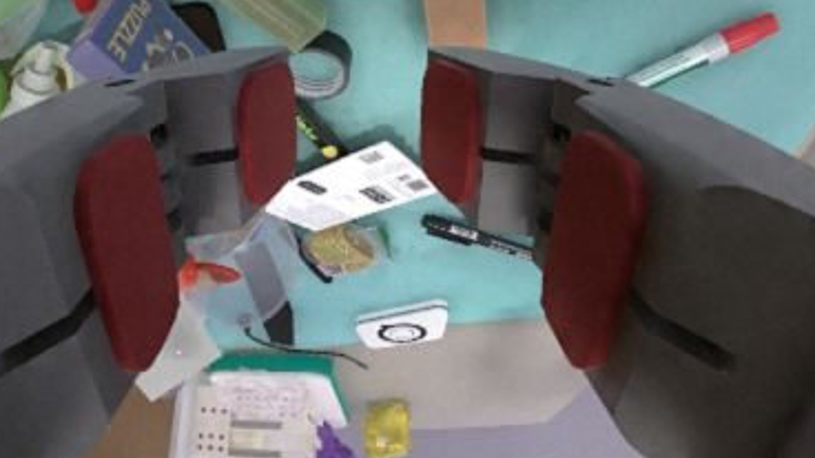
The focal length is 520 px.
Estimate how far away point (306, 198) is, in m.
0.340
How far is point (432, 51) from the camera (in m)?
0.120
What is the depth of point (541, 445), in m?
1.679
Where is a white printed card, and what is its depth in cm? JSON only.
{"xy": [375, 169], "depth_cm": 31.1}
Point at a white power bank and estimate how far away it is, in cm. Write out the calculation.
Location: (428, 326)
Endpoints: (358, 334), (447, 317)
Size in pixels = sqrt((447 - 358)^2 + (334 - 317)^2) = 91 px
True size: about 10.0 cm
Depth = focal length * true size / size in pixels = 520 * 10.0 / 91 = 57.1 cm
